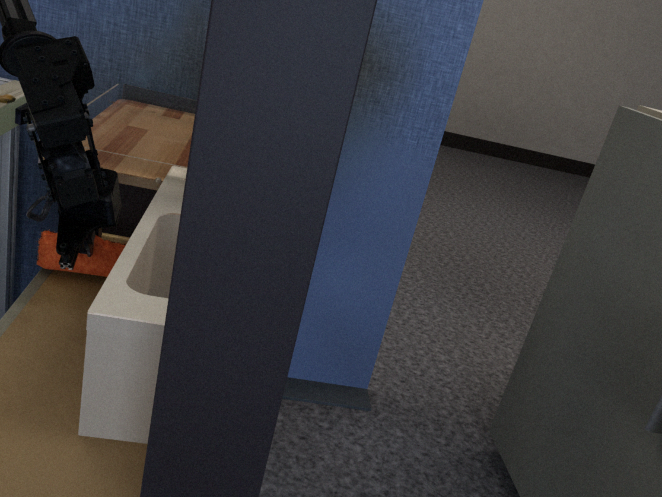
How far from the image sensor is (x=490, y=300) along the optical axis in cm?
200.8

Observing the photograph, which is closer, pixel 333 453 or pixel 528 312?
pixel 333 453

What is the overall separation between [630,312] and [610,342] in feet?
0.199

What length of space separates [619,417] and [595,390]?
2.77 inches

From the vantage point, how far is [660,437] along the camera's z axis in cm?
79.0

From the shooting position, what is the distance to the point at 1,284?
110.4cm

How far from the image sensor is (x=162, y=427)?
0.991 ft

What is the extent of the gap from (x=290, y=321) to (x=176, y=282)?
0.054 metres

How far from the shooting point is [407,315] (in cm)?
177.0

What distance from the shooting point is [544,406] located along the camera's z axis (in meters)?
1.074

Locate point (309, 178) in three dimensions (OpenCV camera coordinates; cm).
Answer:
(-0.9, -2.9, 25.9)

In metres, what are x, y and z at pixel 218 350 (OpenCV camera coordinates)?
(-0.052, 0.047, 0.288)

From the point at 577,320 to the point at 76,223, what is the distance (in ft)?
2.620

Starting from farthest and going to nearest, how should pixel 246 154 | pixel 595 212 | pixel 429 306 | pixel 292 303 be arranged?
pixel 429 306 > pixel 595 212 > pixel 292 303 > pixel 246 154

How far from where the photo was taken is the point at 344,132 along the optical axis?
0.253 meters

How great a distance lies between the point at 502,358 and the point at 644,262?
0.821m

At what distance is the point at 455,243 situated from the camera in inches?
97.12

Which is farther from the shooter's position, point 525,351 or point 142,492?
point 525,351

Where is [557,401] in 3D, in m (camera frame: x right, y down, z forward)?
(0.379, 0.255, 1.038)

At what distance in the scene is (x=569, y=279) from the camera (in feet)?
3.514

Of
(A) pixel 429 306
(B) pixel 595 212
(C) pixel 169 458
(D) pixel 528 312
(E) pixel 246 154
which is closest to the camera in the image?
(E) pixel 246 154

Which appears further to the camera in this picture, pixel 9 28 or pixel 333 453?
pixel 333 453

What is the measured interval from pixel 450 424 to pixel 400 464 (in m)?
0.203
